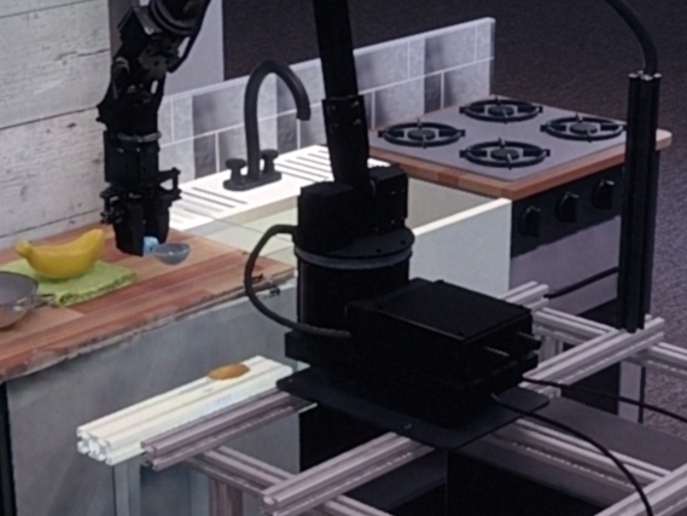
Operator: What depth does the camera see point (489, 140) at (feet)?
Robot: 7.0 feet
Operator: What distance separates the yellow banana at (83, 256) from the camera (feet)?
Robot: 5.6 feet
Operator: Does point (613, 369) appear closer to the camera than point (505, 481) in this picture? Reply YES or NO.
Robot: NO
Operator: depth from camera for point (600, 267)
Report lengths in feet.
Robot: 7.1 feet
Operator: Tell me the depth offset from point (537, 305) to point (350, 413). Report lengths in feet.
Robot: -0.9 feet
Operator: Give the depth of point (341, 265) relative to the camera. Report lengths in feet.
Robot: 4.7 feet
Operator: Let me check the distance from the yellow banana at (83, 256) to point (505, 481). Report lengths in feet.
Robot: 1.5 feet
